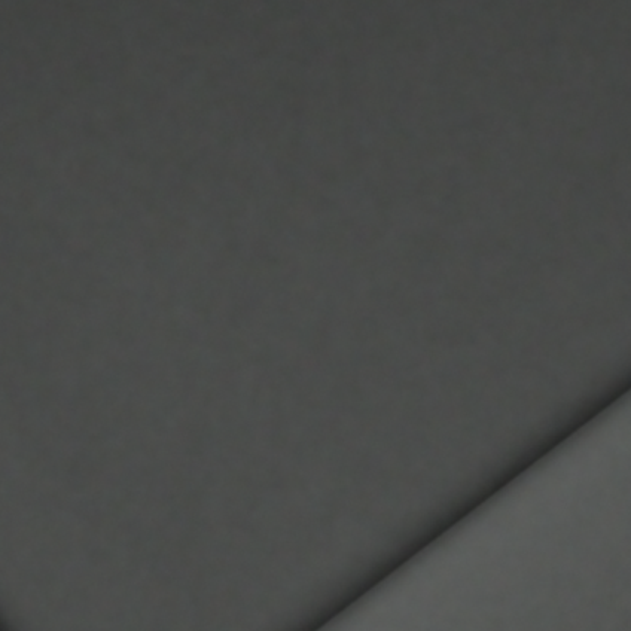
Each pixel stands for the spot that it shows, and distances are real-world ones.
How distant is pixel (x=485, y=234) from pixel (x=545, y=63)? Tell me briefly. Close to 0.007m.
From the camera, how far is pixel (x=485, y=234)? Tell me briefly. Somewhere near 0.029m.
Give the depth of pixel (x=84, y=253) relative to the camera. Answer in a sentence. Its depth is about 0.029m.
